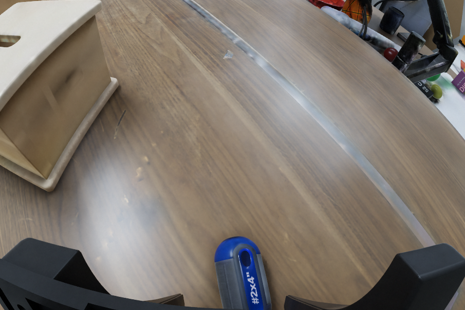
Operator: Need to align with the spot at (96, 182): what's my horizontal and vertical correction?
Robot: Left by 12.6 centimetres, then up by 4.4 centimetres
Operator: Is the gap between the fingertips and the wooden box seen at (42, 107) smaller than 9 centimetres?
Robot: No
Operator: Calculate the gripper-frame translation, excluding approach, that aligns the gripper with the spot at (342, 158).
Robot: Right by 11.6 centimetres, then up by 4.9 centimetres
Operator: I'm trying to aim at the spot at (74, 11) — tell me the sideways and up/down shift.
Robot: Left by 14.1 centimetres, then up by 20.0 centimetres
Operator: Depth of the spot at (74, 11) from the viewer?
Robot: Approx. 16.5 centimetres
